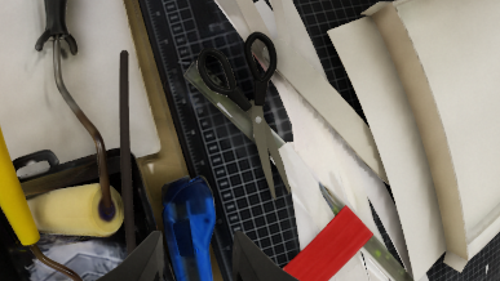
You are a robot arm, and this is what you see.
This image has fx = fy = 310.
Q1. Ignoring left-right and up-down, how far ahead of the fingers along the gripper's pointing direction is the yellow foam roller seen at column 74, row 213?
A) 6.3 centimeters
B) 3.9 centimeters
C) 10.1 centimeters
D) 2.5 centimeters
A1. A)

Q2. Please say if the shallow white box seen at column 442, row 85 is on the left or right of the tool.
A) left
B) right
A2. B)

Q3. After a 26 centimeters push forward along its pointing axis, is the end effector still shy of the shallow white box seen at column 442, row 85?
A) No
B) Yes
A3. A)

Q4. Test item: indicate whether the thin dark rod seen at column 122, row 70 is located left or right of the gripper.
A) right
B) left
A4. B)

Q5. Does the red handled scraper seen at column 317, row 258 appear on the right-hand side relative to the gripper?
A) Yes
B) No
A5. A)

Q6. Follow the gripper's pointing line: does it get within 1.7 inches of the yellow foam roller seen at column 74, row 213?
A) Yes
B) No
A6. B)

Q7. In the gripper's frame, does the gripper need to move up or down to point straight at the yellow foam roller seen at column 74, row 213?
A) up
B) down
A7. B)

